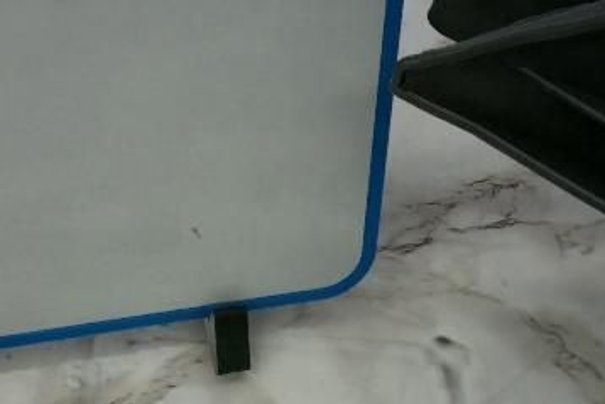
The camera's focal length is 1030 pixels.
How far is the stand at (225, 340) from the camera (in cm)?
42.3
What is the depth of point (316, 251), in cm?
40.2
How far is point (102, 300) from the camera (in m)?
0.39
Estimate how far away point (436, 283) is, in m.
0.45
